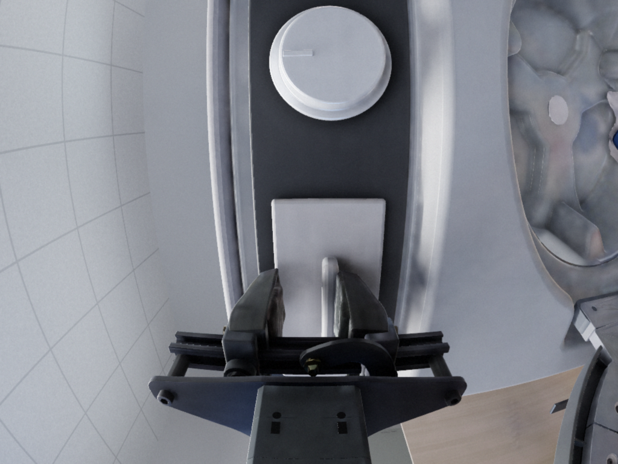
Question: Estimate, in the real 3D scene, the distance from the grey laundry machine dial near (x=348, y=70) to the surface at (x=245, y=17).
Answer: approx 2.2 inches

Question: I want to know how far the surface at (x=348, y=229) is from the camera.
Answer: I'd say 5.4 inches.

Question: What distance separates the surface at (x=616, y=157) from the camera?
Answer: About 8.1 inches.

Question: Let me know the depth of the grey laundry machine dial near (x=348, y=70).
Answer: The camera is 4.0 inches from the grey laundry machine dial near (x=348, y=70).

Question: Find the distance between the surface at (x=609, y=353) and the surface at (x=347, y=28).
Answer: About 8.3 inches, straight-line.

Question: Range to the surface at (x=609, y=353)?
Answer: About 4.3 inches.

